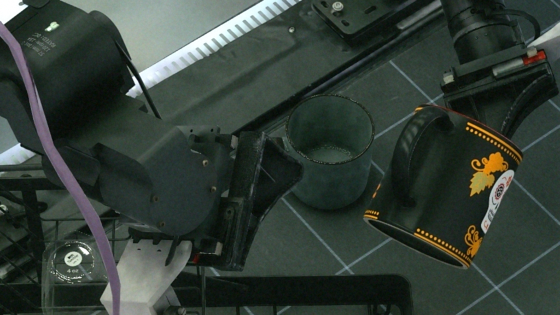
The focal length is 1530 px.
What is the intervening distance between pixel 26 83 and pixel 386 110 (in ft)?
2.57

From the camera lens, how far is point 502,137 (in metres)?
1.32

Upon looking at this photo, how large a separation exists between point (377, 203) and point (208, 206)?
0.36 metres

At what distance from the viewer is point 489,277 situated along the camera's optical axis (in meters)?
1.53

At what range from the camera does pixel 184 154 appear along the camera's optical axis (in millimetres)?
963

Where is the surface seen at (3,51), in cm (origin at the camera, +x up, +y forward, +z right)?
(6.8, 97.0, -17.6)

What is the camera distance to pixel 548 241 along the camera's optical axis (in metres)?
1.56

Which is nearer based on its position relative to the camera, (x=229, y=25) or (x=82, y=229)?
(x=82, y=229)

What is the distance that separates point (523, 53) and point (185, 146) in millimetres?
513

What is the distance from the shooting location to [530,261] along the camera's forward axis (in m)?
1.54

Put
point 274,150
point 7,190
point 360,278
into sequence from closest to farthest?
1. point 274,150
2. point 7,190
3. point 360,278

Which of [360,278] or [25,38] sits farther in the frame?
[360,278]

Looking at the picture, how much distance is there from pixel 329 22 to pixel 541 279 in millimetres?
379

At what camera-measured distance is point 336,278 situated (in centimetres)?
144.8

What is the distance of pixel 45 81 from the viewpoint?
0.96m

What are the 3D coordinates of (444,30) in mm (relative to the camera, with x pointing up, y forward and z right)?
(143, 1723, 186)

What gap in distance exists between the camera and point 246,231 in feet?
3.53

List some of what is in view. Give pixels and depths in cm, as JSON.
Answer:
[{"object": "grey green cup", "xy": [322, 122], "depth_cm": 158.5}, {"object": "black wire dish rack", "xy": [263, 288], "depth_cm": 145.8}]
